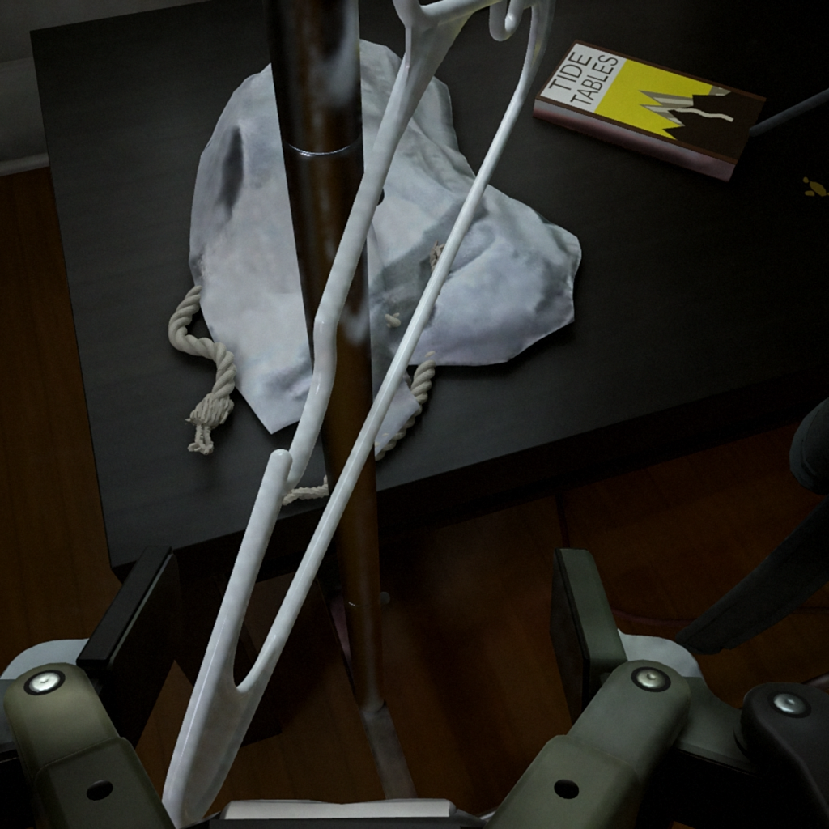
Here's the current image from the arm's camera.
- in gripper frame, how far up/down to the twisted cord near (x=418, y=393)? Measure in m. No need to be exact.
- down: 0.09 m
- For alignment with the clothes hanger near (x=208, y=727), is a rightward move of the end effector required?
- no
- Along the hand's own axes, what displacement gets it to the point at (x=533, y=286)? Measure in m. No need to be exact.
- right: 0.09 m, down: 0.04 m, forward: 0.42 m
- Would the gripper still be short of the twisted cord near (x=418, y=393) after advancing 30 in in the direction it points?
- no
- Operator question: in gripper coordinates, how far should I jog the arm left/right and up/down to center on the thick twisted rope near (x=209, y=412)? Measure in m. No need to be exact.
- left: 0.12 m, down: 0.10 m
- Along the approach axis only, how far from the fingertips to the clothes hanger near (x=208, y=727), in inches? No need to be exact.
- 1 in
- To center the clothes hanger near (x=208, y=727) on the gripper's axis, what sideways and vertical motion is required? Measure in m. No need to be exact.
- left: 0.05 m, down: 0.07 m
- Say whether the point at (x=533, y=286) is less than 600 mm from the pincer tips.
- yes
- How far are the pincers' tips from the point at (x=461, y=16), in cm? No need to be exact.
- 18 cm
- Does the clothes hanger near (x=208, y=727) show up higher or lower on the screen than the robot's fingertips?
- lower
